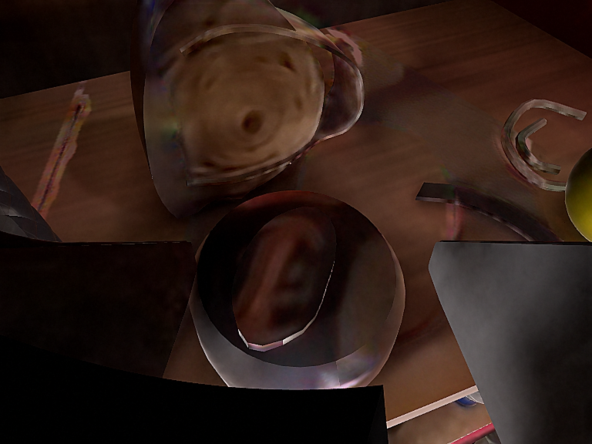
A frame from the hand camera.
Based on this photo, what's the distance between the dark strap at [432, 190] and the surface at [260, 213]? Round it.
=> 12 cm
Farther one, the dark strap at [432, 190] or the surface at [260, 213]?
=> the dark strap at [432, 190]
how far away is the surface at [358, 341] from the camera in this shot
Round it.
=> 12 cm
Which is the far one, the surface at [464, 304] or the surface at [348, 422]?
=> the surface at [464, 304]
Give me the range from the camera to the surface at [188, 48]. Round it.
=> 15 cm
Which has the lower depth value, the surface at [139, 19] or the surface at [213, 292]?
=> the surface at [213, 292]
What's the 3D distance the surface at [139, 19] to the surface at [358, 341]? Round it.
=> 15 cm
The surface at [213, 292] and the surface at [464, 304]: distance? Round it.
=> 8 cm
